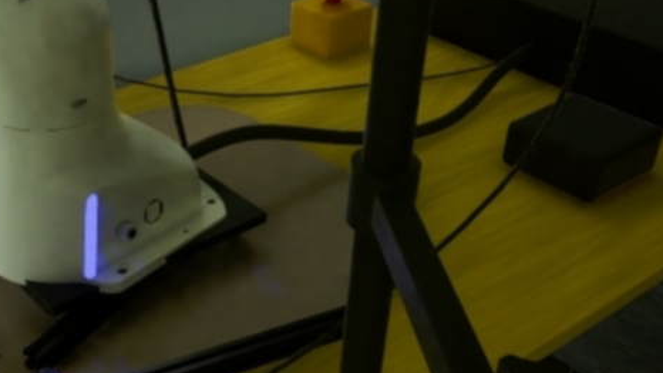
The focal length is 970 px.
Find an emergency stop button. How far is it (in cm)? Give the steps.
Location: (322, 24)
Opposite edges: (291, 18), (372, 18)
Apparent size = 372 - 291 = 81 px
Real size ~ 10.7 cm
Depth = focal length * real size / apparent size = 970 * 10.7 / 81 = 128.1 cm
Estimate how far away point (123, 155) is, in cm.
80.0
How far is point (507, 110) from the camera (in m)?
1.161
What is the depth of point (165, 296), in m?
0.851
